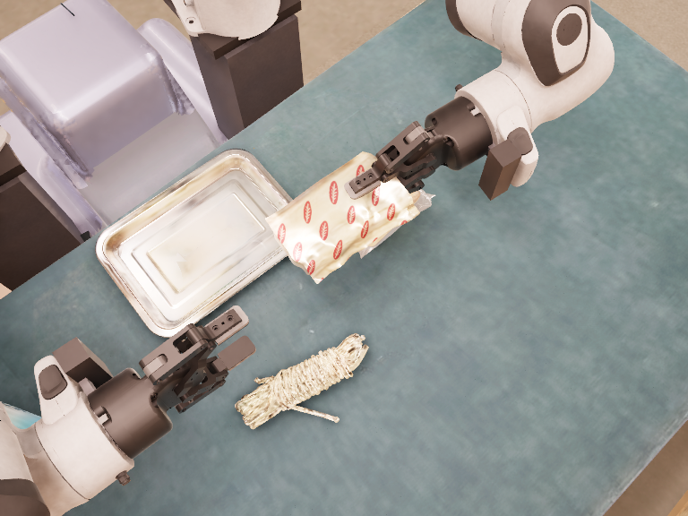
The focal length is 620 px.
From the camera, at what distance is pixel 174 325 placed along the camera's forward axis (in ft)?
2.622

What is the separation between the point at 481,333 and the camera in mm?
808

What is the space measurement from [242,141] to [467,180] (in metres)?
0.338

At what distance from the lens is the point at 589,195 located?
88.7cm

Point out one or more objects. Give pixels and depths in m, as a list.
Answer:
- food packet (314, 227): 0.676 m
- metal tray (162, 249): 0.850 m

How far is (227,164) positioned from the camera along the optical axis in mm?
894

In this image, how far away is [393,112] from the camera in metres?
0.941

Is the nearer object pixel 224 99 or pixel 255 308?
pixel 255 308

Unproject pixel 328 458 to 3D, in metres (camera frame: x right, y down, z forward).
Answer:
(-0.019, 0.243, 0.747)

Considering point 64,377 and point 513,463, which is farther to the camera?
point 513,463

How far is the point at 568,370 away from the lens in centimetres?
79.0

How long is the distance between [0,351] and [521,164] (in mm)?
688

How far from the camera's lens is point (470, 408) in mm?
771

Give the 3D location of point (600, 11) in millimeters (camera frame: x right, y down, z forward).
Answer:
(425, -409, 1020)

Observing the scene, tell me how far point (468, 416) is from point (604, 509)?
0.186 meters

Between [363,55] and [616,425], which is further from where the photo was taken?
[363,55]

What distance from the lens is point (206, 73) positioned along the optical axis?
44.99 inches

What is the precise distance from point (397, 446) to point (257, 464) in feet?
0.560
